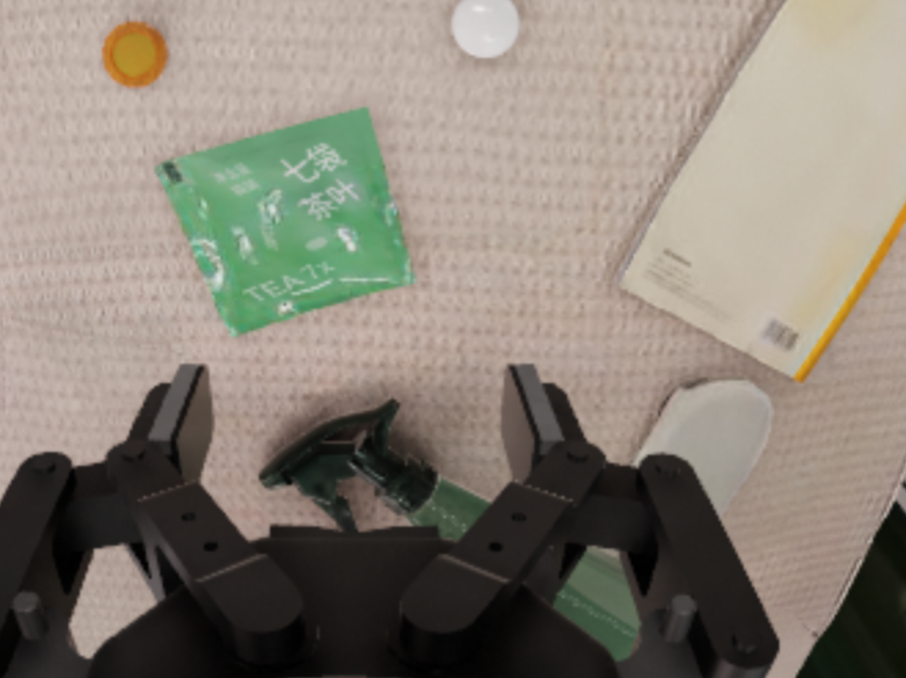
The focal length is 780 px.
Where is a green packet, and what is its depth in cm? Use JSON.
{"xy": [265, 235], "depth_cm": 35.3}
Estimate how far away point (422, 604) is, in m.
0.107
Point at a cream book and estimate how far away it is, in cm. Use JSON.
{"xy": [736, 235], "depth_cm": 36.0}
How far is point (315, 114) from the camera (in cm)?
34.0
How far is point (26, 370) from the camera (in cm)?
38.8
